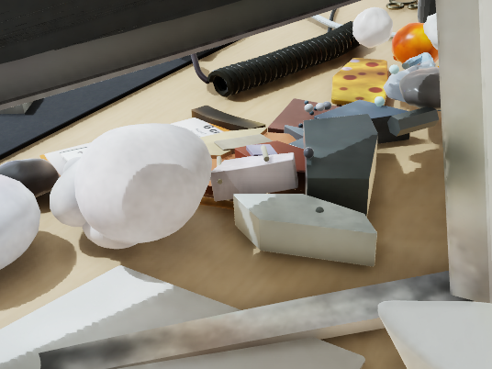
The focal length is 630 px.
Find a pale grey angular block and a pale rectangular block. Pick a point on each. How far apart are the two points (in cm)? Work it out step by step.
Pale grey angular block: pixel (284, 229), depth ≈ 28.7 cm
Pale rectangular block: pixel (264, 180), depth ≈ 32.2 cm
Gap across the image ≈ 2.3 cm
Depth gap = 32.2 - 28.7 = 3.5 cm
Straight-line distance = √(gap across the image² + depth gap²) = √(2.3² + 3.5²) = 4.2 cm
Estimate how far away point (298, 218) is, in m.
0.287
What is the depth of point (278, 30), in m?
0.585
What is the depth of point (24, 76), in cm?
23.7
